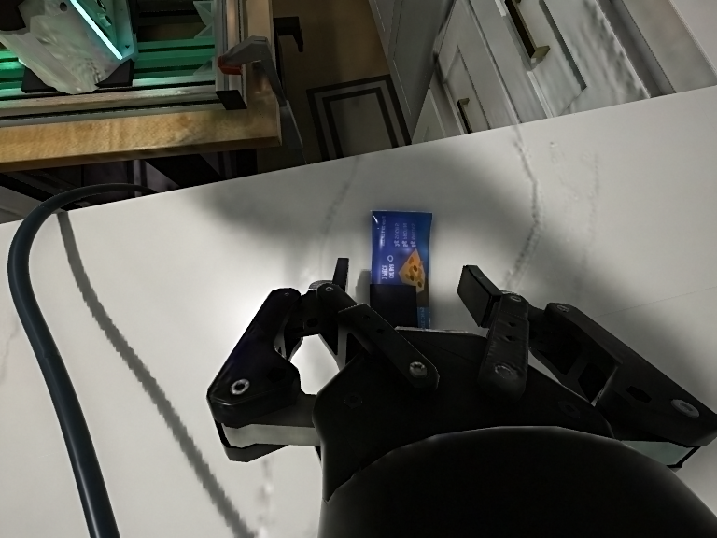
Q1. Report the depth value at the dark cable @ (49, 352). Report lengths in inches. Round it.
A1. Estimated at 6in.

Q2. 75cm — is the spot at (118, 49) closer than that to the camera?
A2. Yes.

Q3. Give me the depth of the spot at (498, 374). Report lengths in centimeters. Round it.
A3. Somewhere near 7cm.

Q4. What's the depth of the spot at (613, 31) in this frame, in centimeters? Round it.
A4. The spot at (613, 31) sits about 34cm away.

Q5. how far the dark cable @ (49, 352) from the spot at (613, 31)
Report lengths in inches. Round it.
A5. roughly 26in

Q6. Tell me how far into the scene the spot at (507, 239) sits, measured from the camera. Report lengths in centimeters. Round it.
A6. Maybe 21cm.

